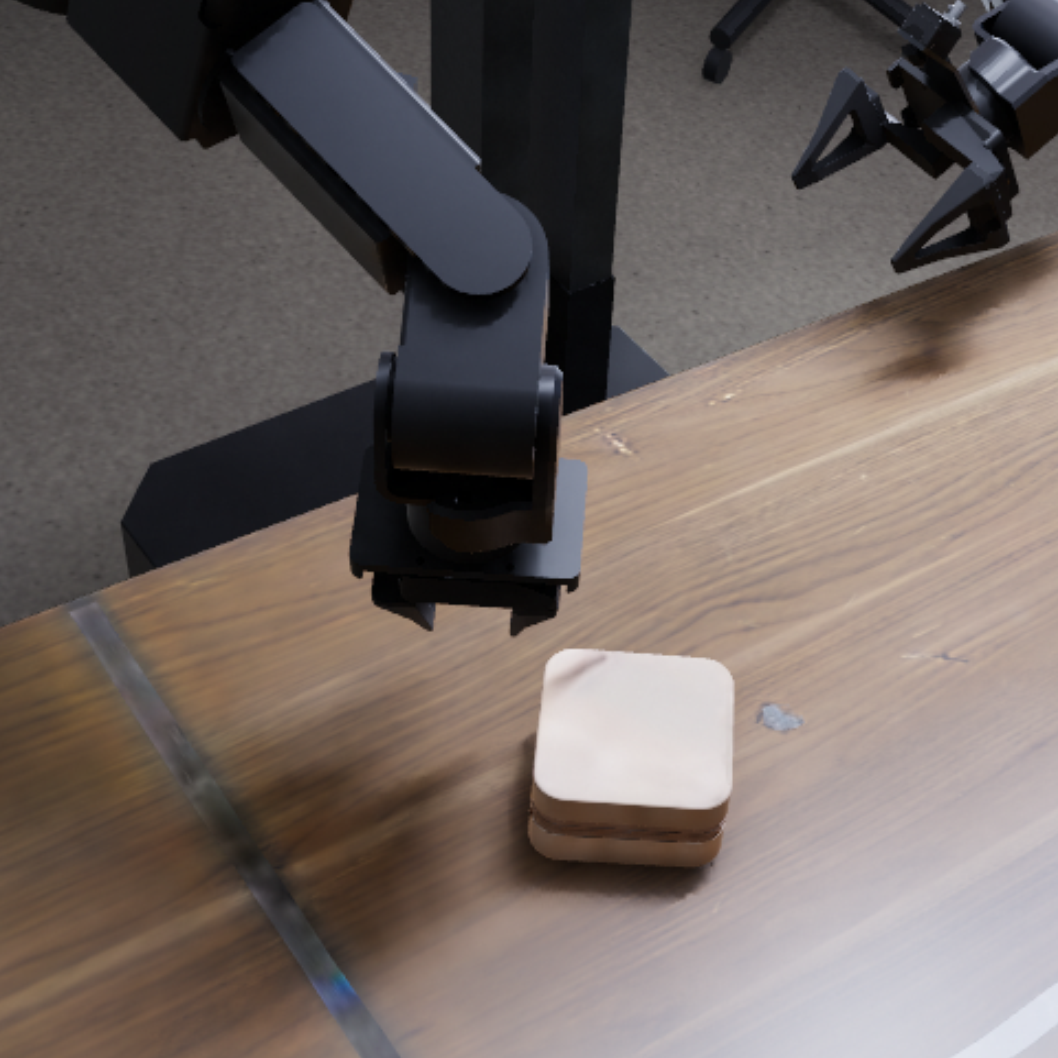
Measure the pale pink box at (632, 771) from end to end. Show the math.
Real size ≈ 10.8 cm
Edges: (626, 864), (641, 653)
Apparent size = sqrt((641 - 626)^2 + (864 - 653)^2) = 212 px
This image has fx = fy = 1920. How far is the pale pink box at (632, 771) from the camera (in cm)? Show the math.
Depth = focal length * real size / apparent size = 1920 * 10.8 / 212 = 97.8 cm
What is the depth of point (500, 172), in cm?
155.6
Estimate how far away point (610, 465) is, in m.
1.16
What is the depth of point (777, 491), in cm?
116.2
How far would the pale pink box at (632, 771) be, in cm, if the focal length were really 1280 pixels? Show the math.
Depth = focal length * real size / apparent size = 1280 * 10.8 / 212 = 65.2 cm
